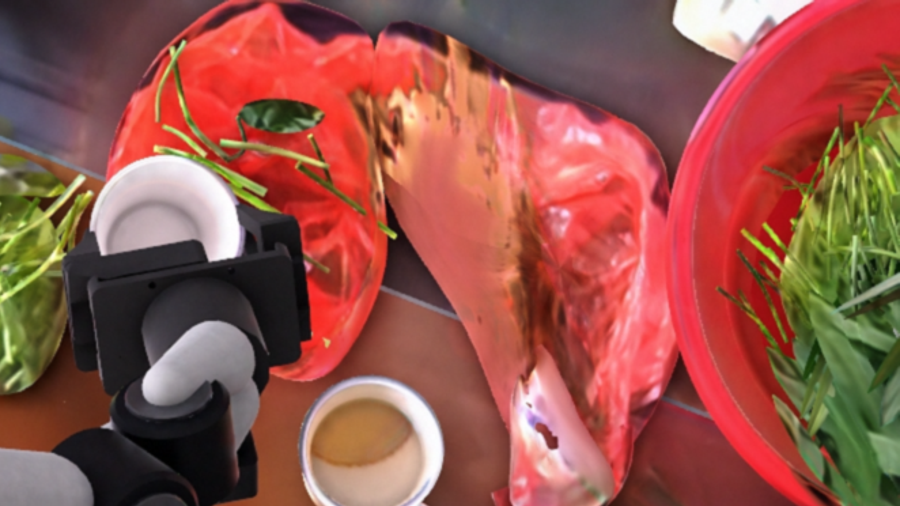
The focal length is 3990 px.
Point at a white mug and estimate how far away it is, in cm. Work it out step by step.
Position in the image: (351, 469)
Endpoints: (301, 467), (440, 471)
Apparent size = √((440 - 301)² + (471 - 467)²) = 139 px
Physical size ≈ 7.6 cm
Distance from the camera = focal length × physical size / apparent size = 3990 × 7.6 / 139 = 218.2 cm
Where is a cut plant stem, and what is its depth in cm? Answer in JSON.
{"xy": [317, 163], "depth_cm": 219.4}
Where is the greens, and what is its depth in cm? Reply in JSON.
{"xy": [868, 195], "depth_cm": 218.9}
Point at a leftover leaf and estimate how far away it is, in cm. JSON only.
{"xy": [280, 114], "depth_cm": 221.0}
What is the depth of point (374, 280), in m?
2.228
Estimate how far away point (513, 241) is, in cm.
223.8
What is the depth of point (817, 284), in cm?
217.8
